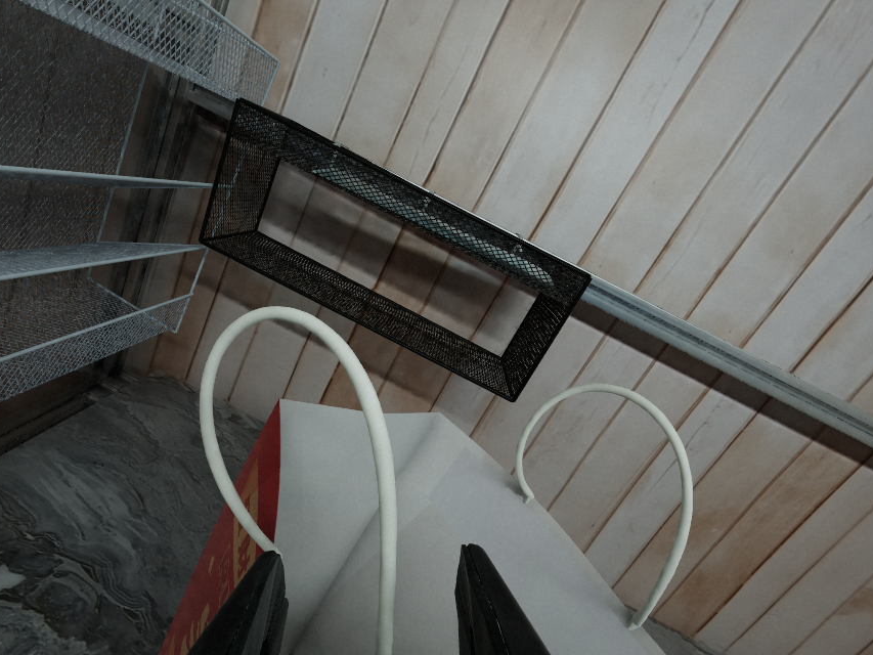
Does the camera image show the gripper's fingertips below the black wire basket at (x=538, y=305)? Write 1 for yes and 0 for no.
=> 1.
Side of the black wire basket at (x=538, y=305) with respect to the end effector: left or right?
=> From what I can see, right.
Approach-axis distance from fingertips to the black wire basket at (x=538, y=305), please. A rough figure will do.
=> 36 centimetres along the approach axis.
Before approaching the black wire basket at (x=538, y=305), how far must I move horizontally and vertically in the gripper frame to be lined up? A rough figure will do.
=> Go 16 centimetres to the right and 8 centimetres down.
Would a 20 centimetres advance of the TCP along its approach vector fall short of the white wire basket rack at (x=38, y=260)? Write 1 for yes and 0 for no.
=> 1
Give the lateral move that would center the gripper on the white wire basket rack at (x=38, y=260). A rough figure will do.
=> 25 centimetres to the left, approximately.
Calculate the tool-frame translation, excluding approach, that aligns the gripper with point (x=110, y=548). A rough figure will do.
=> The in-plane displacement from the gripper axis to point (x=110, y=548) amounts to 24 centimetres to the left and 24 centimetres down.
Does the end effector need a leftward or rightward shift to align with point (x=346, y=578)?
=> Easy: left.
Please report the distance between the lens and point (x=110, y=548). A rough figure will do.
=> Estimated at 37 centimetres.
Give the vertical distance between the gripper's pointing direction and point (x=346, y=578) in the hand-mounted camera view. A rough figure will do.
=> Go 21 centimetres down.
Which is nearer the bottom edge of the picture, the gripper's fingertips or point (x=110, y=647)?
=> Point (x=110, y=647) is nearer the bottom of the picture than the gripper's fingertips.
